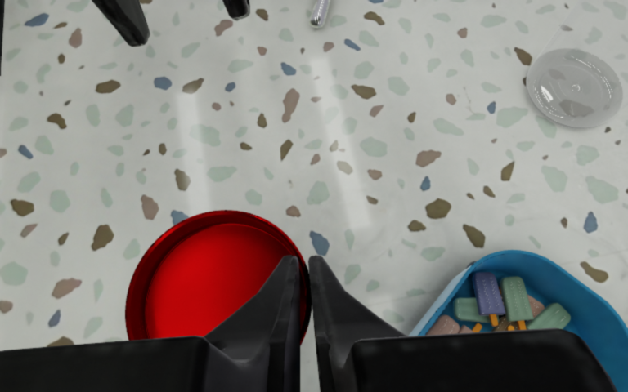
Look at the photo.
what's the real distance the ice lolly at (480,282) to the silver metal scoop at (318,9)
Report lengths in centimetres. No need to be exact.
25 centimeters
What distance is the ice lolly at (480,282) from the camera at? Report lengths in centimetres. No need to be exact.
27 centimeters
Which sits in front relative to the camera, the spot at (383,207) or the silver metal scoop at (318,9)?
The spot at (383,207)
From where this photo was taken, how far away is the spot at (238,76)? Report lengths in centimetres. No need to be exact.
34 centimeters
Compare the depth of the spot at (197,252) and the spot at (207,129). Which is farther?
The spot at (207,129)
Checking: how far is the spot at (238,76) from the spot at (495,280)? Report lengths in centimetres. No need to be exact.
25 centimeters
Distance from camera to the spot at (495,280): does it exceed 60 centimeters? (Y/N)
N
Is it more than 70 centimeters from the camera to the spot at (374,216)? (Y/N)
N
